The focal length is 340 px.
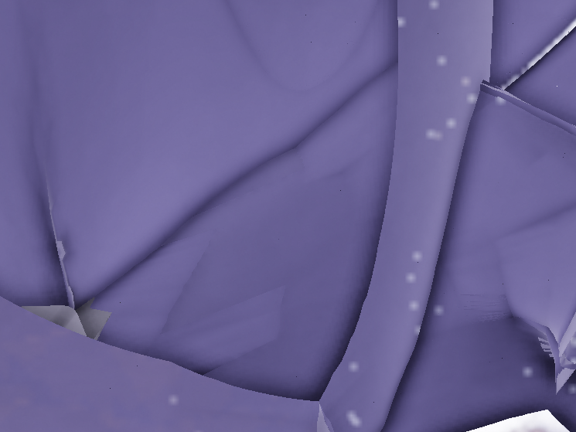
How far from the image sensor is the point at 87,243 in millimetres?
36

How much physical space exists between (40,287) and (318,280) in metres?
0.026

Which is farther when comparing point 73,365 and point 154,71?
point 154,71

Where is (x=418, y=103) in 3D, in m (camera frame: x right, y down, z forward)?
(0.008, -0.006, 0.018)

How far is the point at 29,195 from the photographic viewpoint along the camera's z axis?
33 millimetres

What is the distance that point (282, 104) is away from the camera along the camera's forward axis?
4.4 centimetres

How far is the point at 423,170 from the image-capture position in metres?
0.020

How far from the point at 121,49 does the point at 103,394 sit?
31 mm

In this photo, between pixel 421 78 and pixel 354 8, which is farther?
pixel 354 8

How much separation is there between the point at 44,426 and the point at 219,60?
0.118ft

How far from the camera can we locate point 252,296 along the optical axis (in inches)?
1.27

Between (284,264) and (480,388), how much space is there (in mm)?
19

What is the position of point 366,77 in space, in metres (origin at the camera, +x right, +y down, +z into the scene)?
(0.010, -0.018, 0.042)

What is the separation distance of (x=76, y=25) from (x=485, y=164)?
3.8 centimetres

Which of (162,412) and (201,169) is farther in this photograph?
(201,169)

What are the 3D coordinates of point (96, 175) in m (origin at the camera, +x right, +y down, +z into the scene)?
(-0.019, -0.004, 0.035)

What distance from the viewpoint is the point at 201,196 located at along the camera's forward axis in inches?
1.82

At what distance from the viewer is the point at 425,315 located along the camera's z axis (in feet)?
0.078

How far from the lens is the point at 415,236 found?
0.069 ft

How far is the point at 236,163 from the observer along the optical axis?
46 millimetres
